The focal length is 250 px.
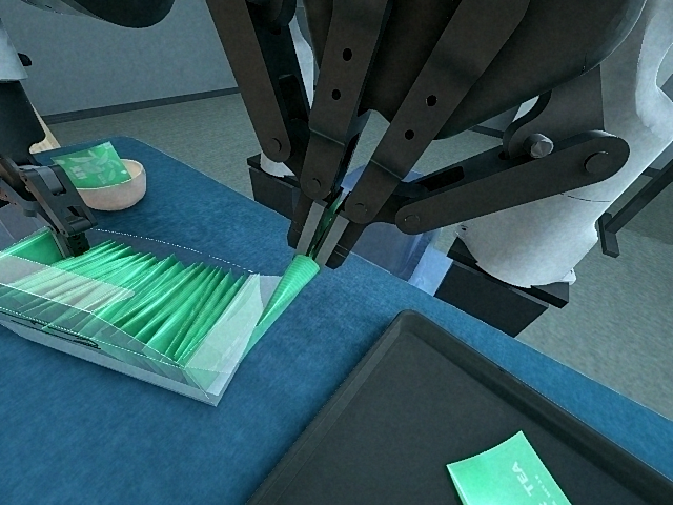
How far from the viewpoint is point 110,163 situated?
465 millimetres

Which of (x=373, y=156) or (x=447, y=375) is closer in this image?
(x=373, y=156)

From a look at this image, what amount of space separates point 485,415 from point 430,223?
267 millimetres

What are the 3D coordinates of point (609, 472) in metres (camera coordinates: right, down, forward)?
(0.244, 0.197, 0.224)

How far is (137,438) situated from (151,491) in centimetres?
4.6

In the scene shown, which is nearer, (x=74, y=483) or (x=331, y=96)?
(x=331, y=96)

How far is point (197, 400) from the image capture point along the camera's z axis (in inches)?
9.67

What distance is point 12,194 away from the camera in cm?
21.9

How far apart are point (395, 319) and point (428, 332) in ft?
0.144

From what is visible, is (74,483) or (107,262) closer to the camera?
(74,483)

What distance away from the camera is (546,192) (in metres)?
0.070

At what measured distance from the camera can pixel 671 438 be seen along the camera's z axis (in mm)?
252

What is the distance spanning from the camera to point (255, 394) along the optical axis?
0.831ft

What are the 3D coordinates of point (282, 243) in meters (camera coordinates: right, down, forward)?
(-0.090, -0.015, 0.418)

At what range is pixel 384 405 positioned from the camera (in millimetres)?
252

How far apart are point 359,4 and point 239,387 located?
29.8 centimetres

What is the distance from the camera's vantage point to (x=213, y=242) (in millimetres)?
408
